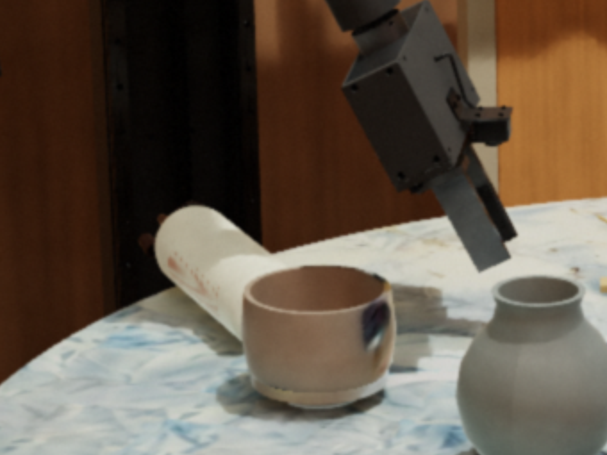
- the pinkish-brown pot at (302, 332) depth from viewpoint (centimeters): 213
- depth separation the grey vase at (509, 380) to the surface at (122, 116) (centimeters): 79
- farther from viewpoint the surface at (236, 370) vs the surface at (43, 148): surface at (43, 148)
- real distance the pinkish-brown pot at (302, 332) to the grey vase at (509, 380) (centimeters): 19
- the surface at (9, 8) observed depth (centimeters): 301
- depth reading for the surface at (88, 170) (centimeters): 309
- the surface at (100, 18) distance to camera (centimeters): 278
